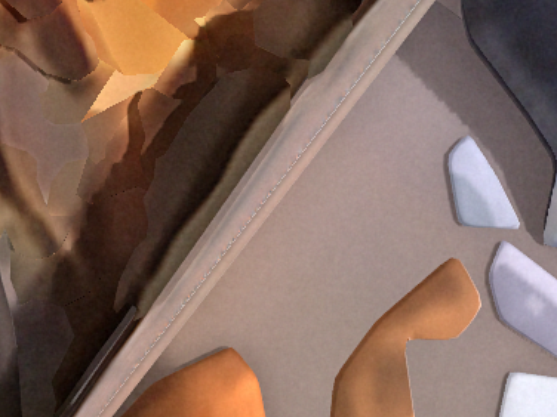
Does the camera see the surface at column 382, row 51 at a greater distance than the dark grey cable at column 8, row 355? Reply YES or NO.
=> NO.
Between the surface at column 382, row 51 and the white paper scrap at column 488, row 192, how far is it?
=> 3.0 inches.
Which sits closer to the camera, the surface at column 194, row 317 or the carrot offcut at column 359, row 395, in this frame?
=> The carrot offcut at column 359, row 395.
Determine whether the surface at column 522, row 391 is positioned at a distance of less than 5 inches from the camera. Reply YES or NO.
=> NO.
